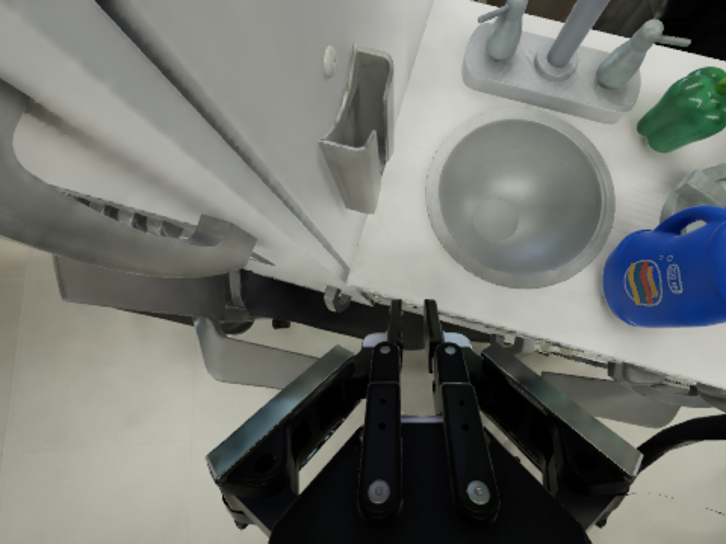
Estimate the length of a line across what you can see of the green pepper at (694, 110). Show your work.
True span ≈ 4.9 cm
Edge pixels: (672, 84), (716, 134)
Apparent span = √((716 - 672)² + (134 - 84)²) = 67 px
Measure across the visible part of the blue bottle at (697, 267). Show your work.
True span ≈ 7.5 cm
Edge pixels: (687, 208), (707, 326)
Apparent span = √((707 - 687)² + (326 - 208)²) = 120 px
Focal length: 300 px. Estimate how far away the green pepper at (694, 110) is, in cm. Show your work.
Distance = focal length · true span / apparent span = 300 · 4.9 / 67 = 21.9 cm
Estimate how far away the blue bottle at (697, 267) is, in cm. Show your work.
Distance = focal length · true span / apparent span = 300 · 7.5 / 120 = 18.8 cm
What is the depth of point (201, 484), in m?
1.017
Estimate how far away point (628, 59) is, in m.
0.237
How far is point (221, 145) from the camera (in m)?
0.075
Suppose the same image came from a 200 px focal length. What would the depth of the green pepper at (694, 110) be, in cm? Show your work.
Distance = focal length · true span / apparent span = 200 · 4.9 / 67 = 14.6 cm
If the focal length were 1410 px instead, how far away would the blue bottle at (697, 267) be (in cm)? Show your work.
Distance = focal length · true span / apparent span = 1410 · 7.5 / 120 = 88.1 cm
